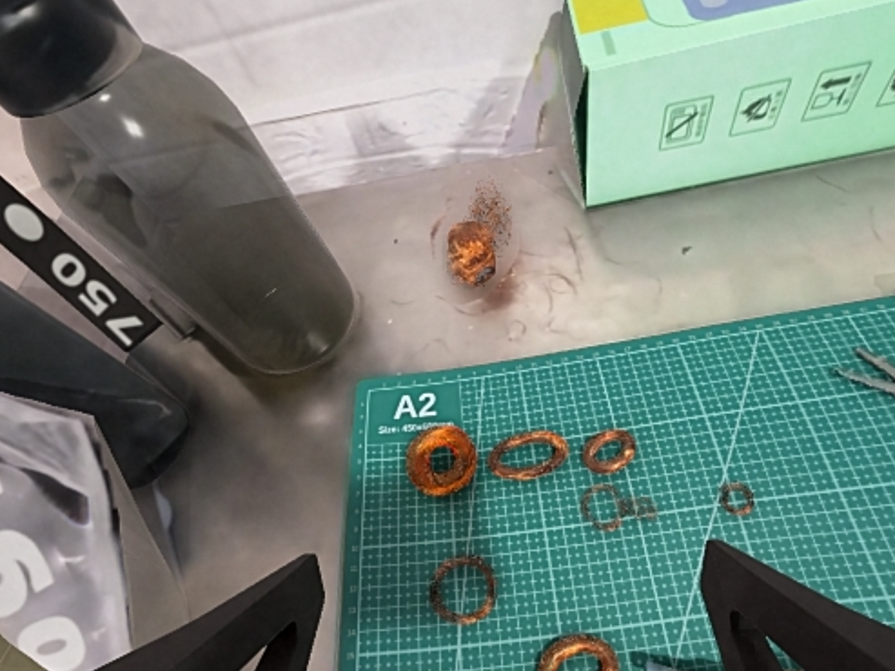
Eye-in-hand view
The side offset from the fingertips to the mint green cardboard box at (707,38) works out to 11.8 centimeters right.
The distance separating the tall dark bottle at (97,145) from the fingertips is 24.8 centimeters.
In the left-right direction, the surface at (140,44) is displaced from the claw by 16.7 centimeters left.
The forward offset of the mint green cardboard box at (707,38) from the gripper's fingertips along the tool axis is 26.2 centimeters.
